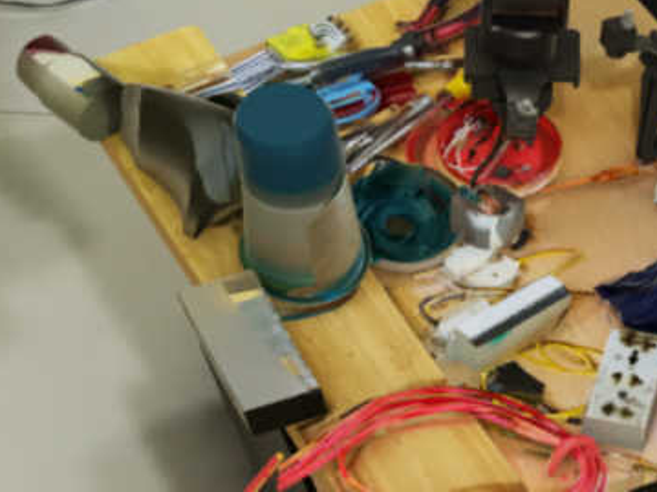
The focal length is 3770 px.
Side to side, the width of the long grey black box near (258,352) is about 0.07 m.
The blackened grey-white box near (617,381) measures 0.05 m across.
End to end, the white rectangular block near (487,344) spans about 0.12 m.
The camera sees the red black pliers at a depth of 3.52 m.
